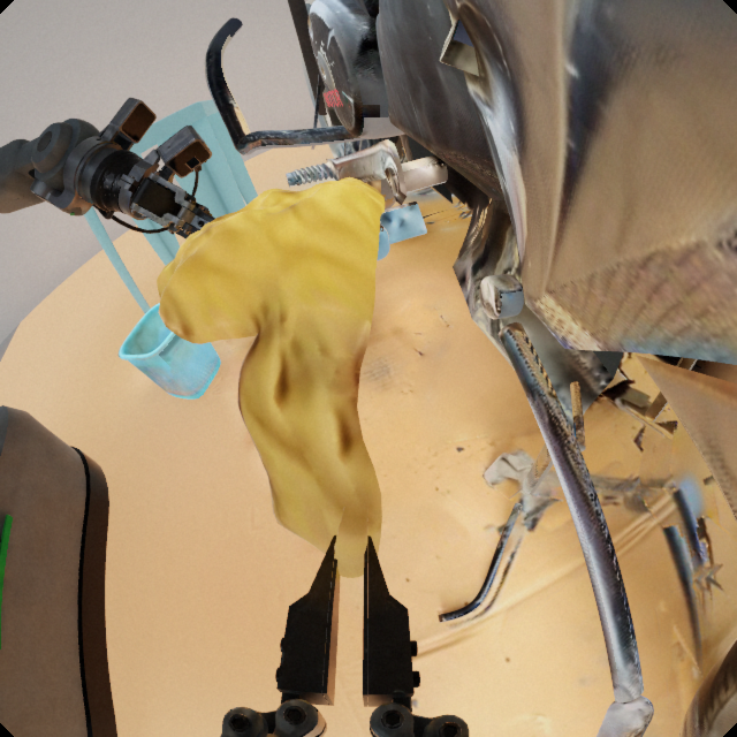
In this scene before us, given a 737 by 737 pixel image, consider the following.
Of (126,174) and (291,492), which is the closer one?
(291,492)

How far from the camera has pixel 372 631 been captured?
0.247ft

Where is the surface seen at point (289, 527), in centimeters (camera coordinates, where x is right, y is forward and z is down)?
(-3.4, 13.7, 6.8)

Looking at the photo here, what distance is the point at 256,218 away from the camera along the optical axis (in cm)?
16.4

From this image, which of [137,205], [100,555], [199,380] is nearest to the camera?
[137,205]

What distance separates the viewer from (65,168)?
0.23 m

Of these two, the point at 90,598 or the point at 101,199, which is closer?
the point at 101,199

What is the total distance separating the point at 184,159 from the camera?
26.6 cm

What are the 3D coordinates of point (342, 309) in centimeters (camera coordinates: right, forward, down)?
(-1.0, 13.8, -2.4)

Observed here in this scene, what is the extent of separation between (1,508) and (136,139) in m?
0.45

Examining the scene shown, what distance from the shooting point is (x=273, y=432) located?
0.430 feet

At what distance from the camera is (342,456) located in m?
0.13

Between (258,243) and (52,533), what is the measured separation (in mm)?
449

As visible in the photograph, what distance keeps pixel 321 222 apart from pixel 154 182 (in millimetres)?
207

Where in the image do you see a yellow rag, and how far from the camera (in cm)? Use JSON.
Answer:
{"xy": [320, 249], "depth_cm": 14.2}

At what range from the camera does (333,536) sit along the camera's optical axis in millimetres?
116

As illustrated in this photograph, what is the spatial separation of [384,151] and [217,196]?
67.2 centimetres

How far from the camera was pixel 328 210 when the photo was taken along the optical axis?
0.501 feet
